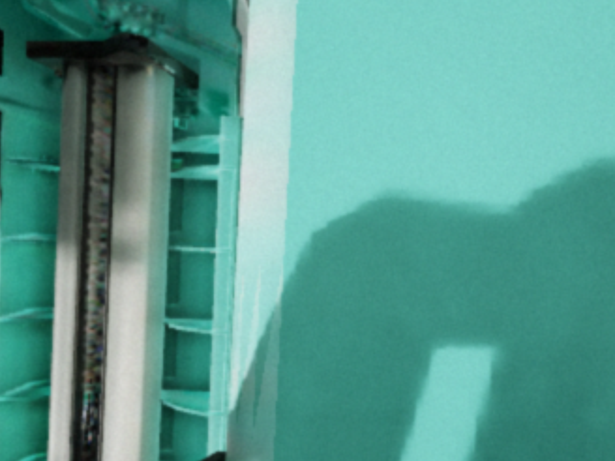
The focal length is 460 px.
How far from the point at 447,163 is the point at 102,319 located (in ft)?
0.601

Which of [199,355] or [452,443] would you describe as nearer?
[452,443]

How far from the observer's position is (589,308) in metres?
0.072

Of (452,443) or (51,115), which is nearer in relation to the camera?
(452,443)

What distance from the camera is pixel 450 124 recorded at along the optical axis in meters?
0.084

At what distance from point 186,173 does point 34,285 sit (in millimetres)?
86

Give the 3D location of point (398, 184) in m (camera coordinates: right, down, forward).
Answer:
(0.018, -0.009, 0.086)

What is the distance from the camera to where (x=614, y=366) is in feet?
0.230

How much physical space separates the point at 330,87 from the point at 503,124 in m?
0.033

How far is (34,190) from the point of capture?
255 mm

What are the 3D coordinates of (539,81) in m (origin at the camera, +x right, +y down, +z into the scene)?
(0.043, -0.028, 0.079)

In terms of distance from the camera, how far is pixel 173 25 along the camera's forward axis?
25.0 centimetres

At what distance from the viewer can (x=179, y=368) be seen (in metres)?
0.238

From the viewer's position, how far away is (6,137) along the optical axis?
0.243m

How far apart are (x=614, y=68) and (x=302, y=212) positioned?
0.064 meters

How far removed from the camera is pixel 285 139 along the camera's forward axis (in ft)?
0.309

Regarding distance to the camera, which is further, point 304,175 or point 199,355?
point 199,355
